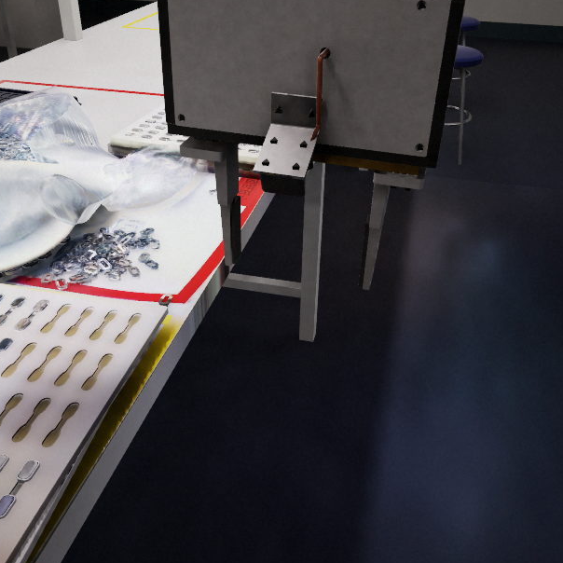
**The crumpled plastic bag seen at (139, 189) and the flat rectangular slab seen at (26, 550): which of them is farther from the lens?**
The crumpled plastic bag.

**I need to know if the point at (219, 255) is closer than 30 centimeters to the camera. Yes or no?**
No.

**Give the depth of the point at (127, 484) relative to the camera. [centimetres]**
Around 132.6 centimeters.

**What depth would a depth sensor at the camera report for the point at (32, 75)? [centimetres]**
Around 119.6 centimeters.

